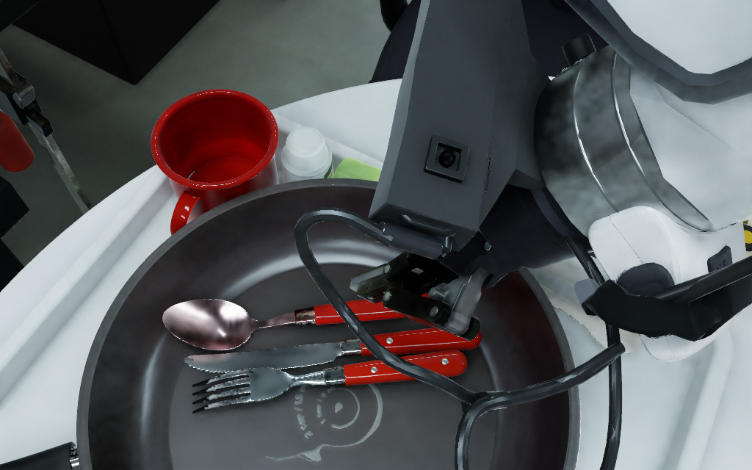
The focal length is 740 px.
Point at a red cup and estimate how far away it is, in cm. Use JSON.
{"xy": [213, 140], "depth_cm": 59.9}
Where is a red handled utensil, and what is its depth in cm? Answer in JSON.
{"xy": [222, 332], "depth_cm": 53.4}
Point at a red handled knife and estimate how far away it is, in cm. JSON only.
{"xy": [288, 357], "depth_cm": 52.4}
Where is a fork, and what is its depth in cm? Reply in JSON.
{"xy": [355, 373], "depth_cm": 50.9}
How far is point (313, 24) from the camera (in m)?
1.723
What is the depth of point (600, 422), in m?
0.514
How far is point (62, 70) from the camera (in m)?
1.635
